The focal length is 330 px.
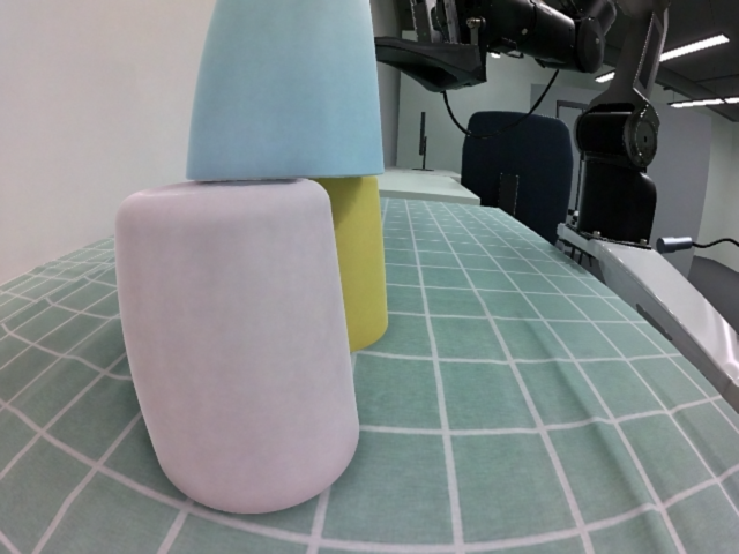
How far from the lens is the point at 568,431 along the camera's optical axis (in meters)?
0.10

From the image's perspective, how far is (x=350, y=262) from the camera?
0.14 m

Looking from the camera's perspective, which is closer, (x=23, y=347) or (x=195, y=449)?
(x=195, y=449)

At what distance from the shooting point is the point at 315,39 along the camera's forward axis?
7.6cm

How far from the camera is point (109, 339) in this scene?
0.14 m

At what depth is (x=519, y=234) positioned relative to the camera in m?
0.43

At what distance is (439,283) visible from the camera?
0.810ft

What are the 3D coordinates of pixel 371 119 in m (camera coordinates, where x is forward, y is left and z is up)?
(0.098, -0.001, 0.051)

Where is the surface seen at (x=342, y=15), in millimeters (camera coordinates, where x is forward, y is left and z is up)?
(79, 8, 80)

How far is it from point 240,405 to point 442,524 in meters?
0.07

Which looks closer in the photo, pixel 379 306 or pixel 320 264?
pixel 320 264

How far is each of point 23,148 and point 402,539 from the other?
45.9cm

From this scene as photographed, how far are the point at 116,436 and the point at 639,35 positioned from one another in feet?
1.94

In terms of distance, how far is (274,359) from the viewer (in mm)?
65

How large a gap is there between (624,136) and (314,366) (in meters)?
0.36

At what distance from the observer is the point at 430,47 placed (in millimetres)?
166
